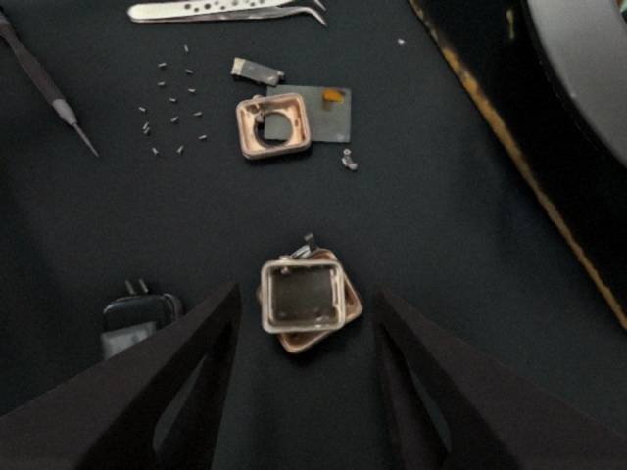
- How far is the empty watch case located at (314, 288) from me, looking through this camera (cm)? Number only.
= 14.4
- How far is the curved metal tweezers located at (266, 10) from me, looking through this camera (cm)? Number only.
= 18.8
- How far is the rose gold watch case located at (246, 112) from me, looking through this camera (cm)? Number only.
= 17.5
- How far is point (526, 60) from me, looking through this camera (cm)? Number only.
= 14.6
